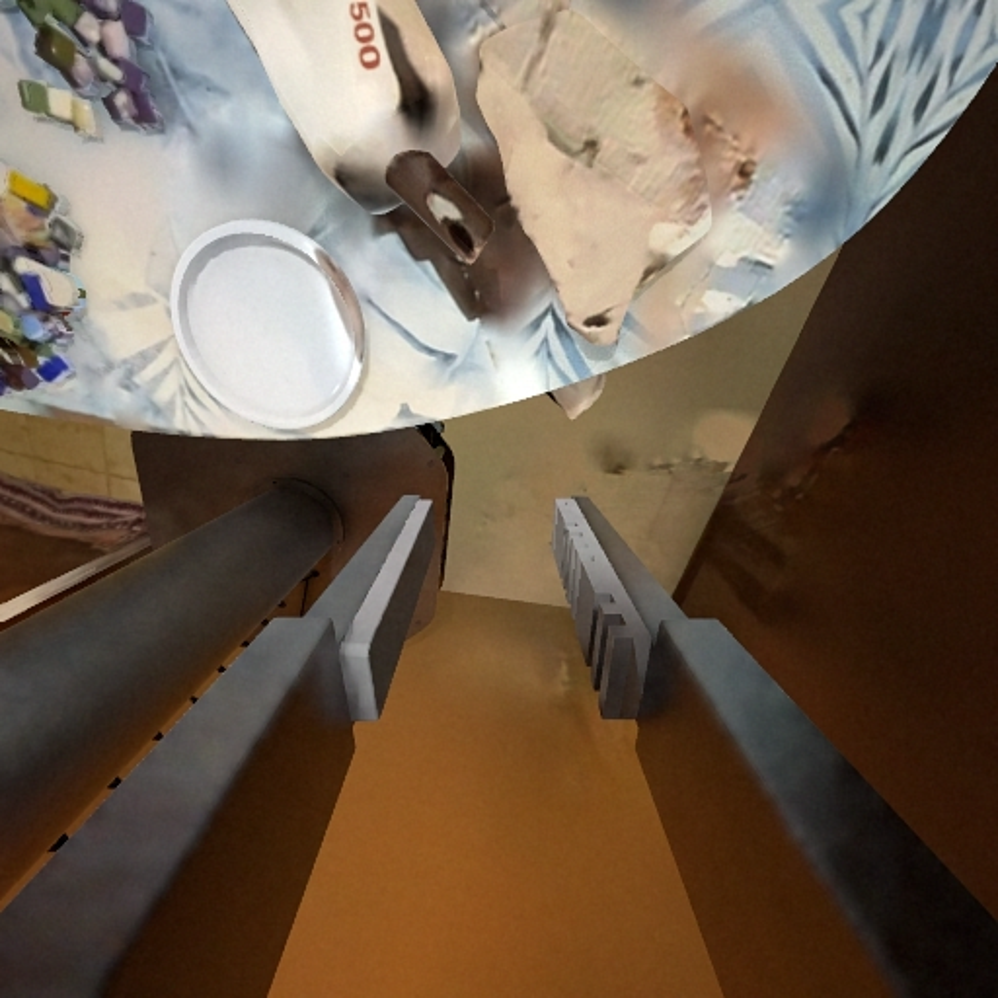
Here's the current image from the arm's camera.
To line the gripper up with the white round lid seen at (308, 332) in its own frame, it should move 4.7 inches left and 1.9 inches up.
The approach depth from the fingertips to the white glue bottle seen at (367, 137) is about 5.1 inches.
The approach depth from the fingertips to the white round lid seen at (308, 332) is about 7.4 inches.
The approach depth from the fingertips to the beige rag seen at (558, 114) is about 7.2 inches.
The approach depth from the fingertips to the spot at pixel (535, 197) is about 7.3 inches.
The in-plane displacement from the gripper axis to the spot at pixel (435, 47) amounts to 0.9 inches left and 6.0 inches up.
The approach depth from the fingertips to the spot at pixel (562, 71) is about 7.2 inches.
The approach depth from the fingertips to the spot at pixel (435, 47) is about 5.2 inches.
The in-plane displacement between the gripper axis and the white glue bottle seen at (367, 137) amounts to 2.2 inches left and 4.8 inches up.
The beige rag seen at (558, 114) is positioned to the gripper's right.
